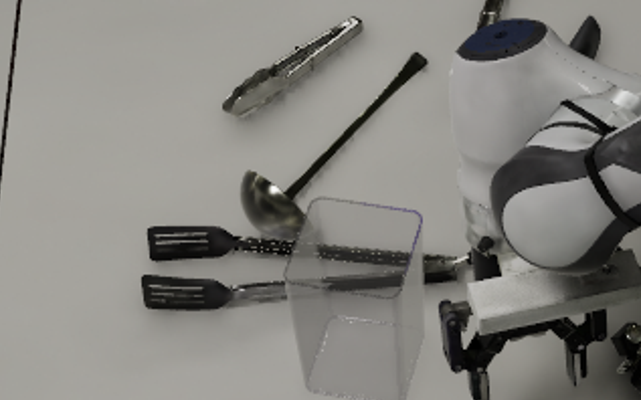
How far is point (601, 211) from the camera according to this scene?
1.224m

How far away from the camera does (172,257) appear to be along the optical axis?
179.2 cm

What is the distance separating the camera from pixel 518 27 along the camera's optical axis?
4.396 ft

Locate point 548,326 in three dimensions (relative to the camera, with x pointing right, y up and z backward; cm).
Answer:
(18.8, -10.4, -147.3)

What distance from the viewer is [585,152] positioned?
4.008ft

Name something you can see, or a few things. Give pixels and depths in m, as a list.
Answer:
- metal ladle (257, 196): 1.742 m
- clear utensil holder (342, 322): 1.570 m

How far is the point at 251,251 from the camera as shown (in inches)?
69.95

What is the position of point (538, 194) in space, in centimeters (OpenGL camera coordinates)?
(15.1, 0.4, -123.9)

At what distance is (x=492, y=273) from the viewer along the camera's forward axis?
4.675 ft

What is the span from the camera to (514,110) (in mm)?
1326

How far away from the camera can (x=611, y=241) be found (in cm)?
124.0
